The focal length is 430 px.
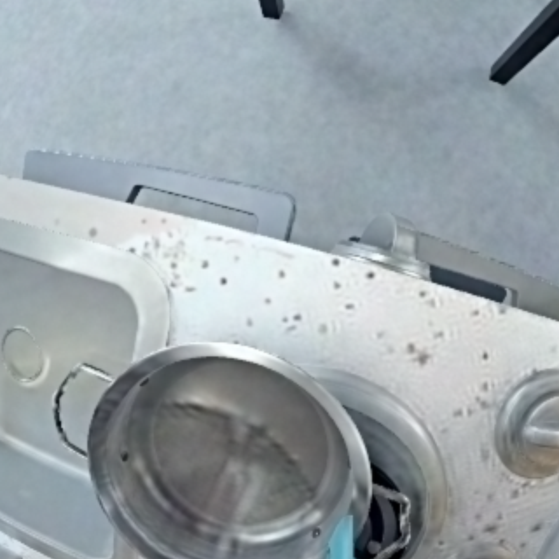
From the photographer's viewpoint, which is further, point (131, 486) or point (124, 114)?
point (124, 114)

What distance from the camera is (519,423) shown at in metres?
0.162

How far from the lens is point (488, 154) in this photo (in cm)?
73.1

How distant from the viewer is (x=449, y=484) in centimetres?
17.2

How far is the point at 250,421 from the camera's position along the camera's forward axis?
0.521 ft

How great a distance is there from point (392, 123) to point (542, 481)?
0.702m

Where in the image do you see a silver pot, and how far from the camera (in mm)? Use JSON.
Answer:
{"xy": [177, 453], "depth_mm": 163}

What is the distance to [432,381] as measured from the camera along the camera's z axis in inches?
6.71

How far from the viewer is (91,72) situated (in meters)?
0.802

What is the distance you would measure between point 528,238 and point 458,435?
701 millimetres

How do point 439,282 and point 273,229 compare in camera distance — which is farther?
point 439,282

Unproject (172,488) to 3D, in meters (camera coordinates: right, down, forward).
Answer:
(-0.047, 0.086, 0.164)

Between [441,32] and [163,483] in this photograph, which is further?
[441,32]

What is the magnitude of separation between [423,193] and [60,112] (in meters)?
0.765

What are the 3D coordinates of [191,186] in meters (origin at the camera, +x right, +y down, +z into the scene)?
(-0.065, -0.069, 0.312)

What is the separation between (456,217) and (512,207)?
118mm

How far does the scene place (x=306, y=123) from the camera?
2.504 feet

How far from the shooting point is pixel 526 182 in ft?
2.378
